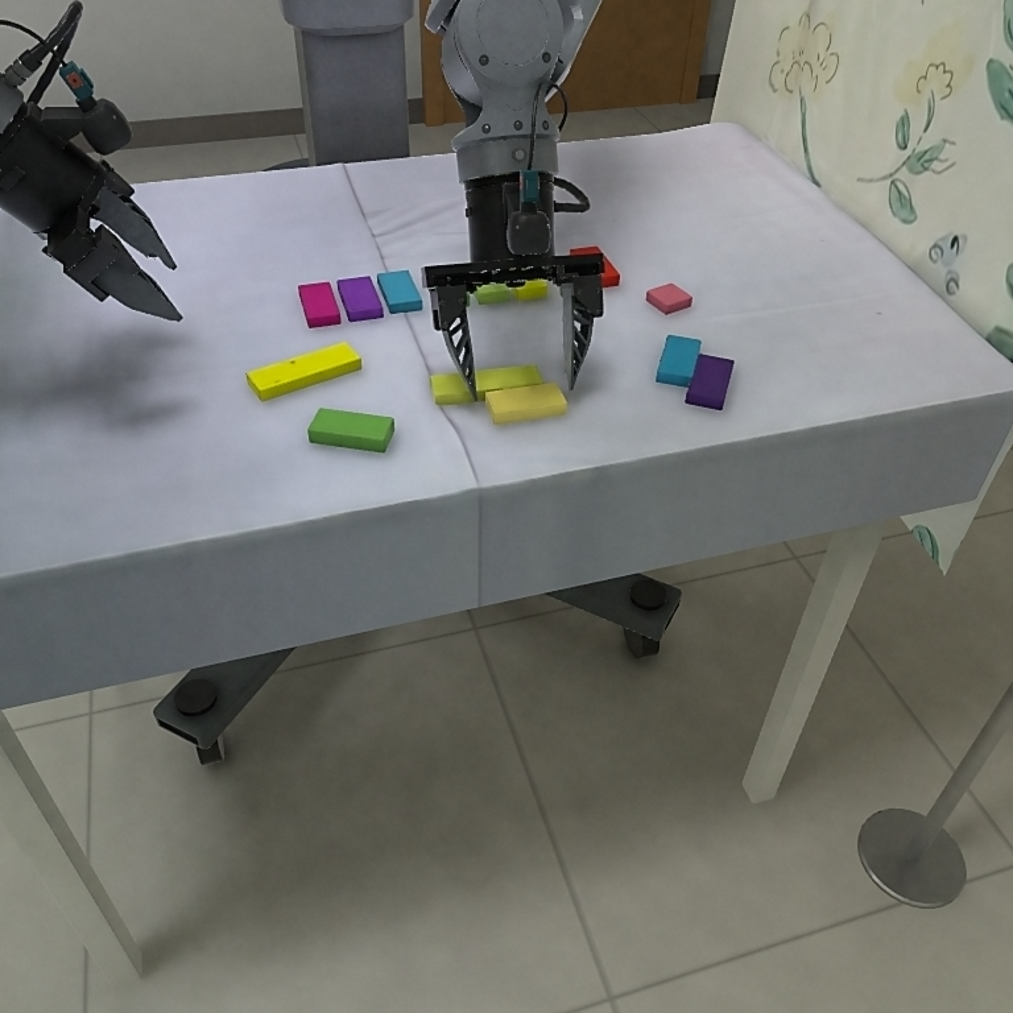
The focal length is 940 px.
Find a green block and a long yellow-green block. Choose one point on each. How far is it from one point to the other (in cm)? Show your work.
Green block: pixel (372, 431), depth ≈ 70.9 cm
Long yellow-green block: pixel (496, 379), depth ≈ 76.7 cm
Gap across the image ≈ 10.5 cm
Depth gap = 76.7 − 70.9 = 5.8 cm
Distance = √(gap across the image² + depth gap²) = √(10.5² + 5.8²) = 12.0 cm
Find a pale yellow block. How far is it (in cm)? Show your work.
Pixel: (540, 402)
Opposite edges: (488, 409), (564, 398)
Size in pixels = √((564 − 488)² + (409 − 398)²) = 77 px
Physical size ≈ 6.2 cm
Distance from the camera = focal length × physical size / size in pixels = 940 × 6.2 / 77 = 75.7 cm
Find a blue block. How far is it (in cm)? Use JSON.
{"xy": [677, 375], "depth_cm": 78.0}
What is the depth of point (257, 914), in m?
1.189
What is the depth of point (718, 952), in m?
1.168
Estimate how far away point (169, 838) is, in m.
1.262
